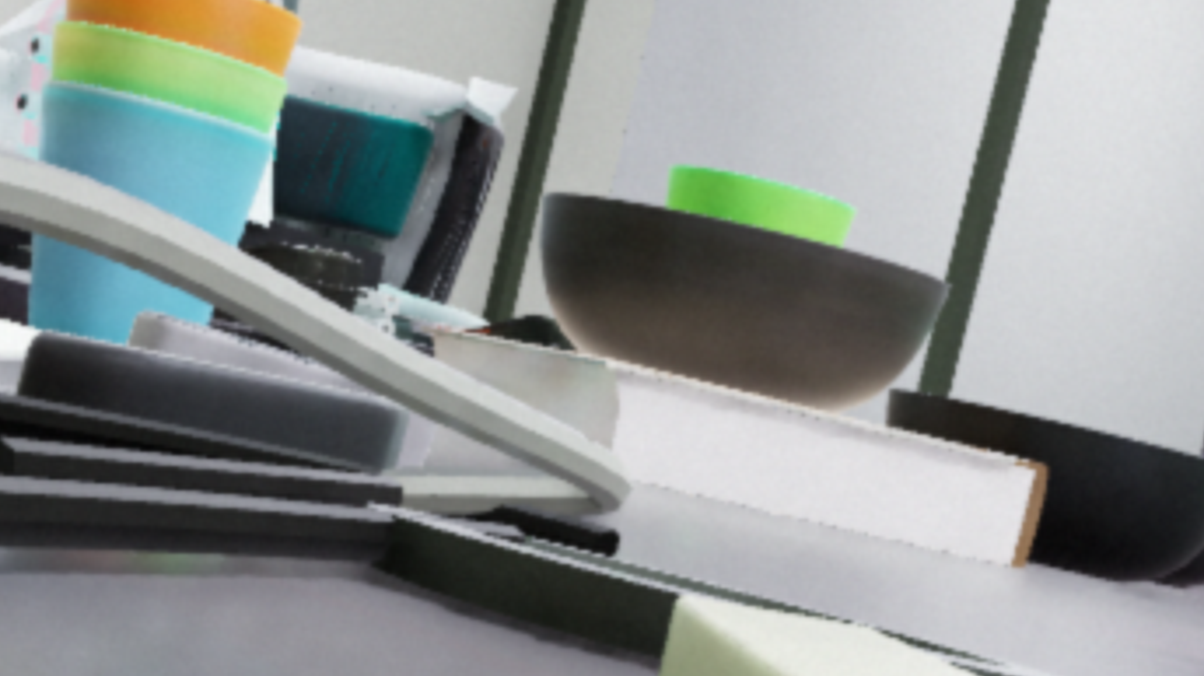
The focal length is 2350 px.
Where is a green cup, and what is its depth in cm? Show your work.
Position in the image: (232, 85)
Opposite edges: (53, 44), (279, 103)
Size in pixels = √((279 - 53)² + (103 - 44)²) = 234 px
Real size ≈ 7.5 cm
Distance = focal length · real size / size in pixels = 2350 · 7.5 / 234 = 75.3 cm
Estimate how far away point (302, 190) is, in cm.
143.1
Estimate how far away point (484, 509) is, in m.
0.33
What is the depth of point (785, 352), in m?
0.91
